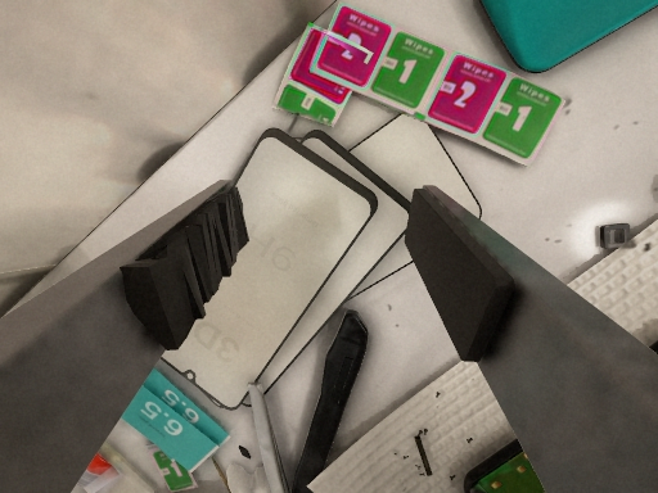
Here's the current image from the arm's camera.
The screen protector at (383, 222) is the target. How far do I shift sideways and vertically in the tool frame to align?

The alignment correction needed for the screen protector at (383, 222) in gripper coordinates is 2.8 cm to the right and 2.2 cm down.

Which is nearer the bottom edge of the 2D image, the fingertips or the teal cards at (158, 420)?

The teal cards at (158, 420) is closer to the bottom edge than the fingertips.

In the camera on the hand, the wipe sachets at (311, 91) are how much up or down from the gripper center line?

You need 3.5 cm up.

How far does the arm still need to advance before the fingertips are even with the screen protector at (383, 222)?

Roughly 4.3 cm ahead of the tips.

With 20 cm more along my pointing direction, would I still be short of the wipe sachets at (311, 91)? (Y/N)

N

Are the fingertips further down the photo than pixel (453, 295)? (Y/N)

N.

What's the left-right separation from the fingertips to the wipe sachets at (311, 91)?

1.0 cm to the left or so.

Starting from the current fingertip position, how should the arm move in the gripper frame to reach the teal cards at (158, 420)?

Travel 10.9 cm to the left, 14.9 cm down and 1.1 cm forward.

